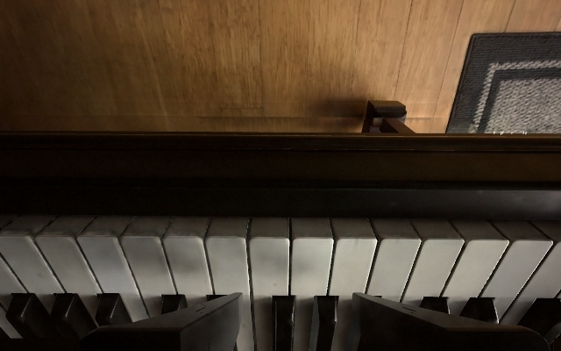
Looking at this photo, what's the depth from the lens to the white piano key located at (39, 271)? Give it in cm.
Close to 16.1cm.
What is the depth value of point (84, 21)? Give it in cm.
That's 76.0cm.
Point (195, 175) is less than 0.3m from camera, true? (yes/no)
yes
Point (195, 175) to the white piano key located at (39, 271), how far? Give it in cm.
About 11.1cm.
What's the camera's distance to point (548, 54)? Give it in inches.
The camera is 30.6in from point (548, 54).
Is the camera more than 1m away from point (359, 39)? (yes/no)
no
